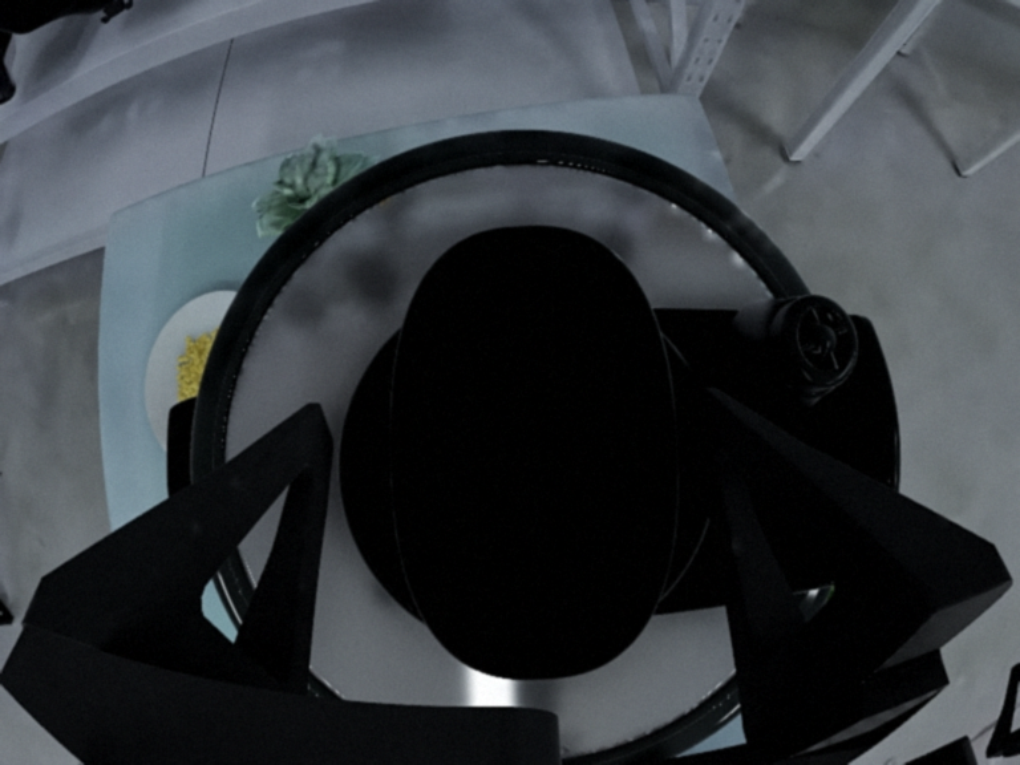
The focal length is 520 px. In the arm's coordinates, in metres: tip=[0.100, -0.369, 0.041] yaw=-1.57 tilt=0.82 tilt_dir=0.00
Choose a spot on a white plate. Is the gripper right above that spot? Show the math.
White plate: at (166, 389)
Going straight down, the gripper lands at: (512, 419)
Error right in the image ≈ -0.304 m
Error up in the image ≈ 0.049 m
Image right, in the arm's axes = (cos(yaw), sin(yaw)) = (cos(-1.57), sin(-1.57)) = (0.001, -1.000)
Image up, in the arm's axes = (-sin(yaw), cos(yaw)) = (1.000, 0.001)
Move = error right × image right + error up × image up = -0.304 × (0.001, -1.000) + 0.049 × (1.000, 0.001) = (0.049, 0.304) m
Goal = tip + move = (0.100, -0.369) + (0.049, 0.304) = (0.149, -0.065) m
Length of the move = √(0.049² + 0.304²) = 0.308 m
Lined up (within 0.02 m)? 0.308 ≥ 0.02, so no
